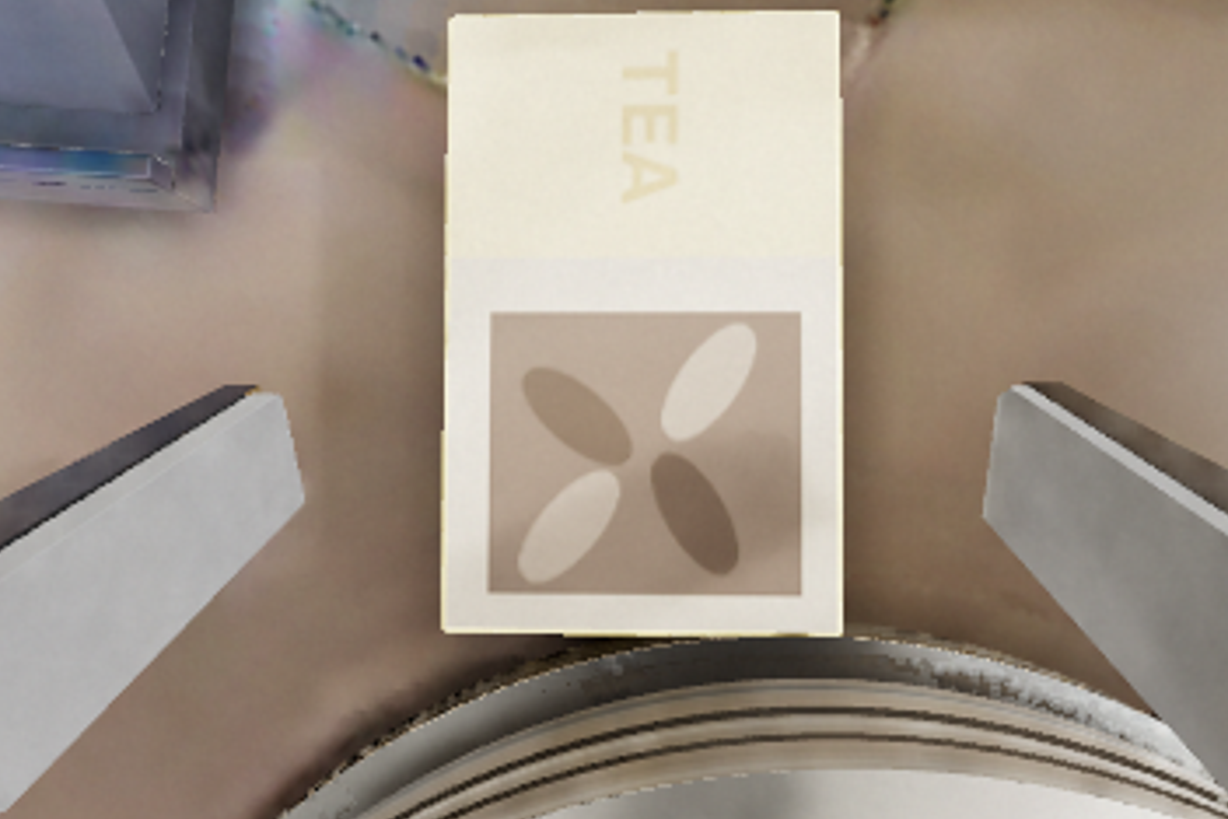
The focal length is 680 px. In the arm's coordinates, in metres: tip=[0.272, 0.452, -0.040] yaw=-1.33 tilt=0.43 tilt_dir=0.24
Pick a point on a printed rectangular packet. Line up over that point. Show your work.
Printed rectangular packet: pixel (708, 229)
Where the gripper would land: (638, 448)
Error right in the image ~ 0.010 m
Error up in the image ~ 0.032 m
Image right, in the arm's axes = (cos(yaw), sin(yaw)) = (cos(-1.33), sin(-1.33)) = (0.238, -0.971)
Image up, in the arm's axes = (-sin(yaw), cos(yaw)) = (0.971, 0.238)
Move = error right * image right + error up * image up = 0.010 * (0.238, -0.971) + 0.032 * (0.971, 0.238) = (0.033, -0.002) m
New position = tip + move = (0.272, 0.452) + (0.033, -0.002) = (0.305, 0.450) m
Distance to move = sqrt(0.033**2 + (-0.002)**2) = 0.033 m
Lined up to begin with (within 0.02 m)? 0.033 >= 0.02, so no
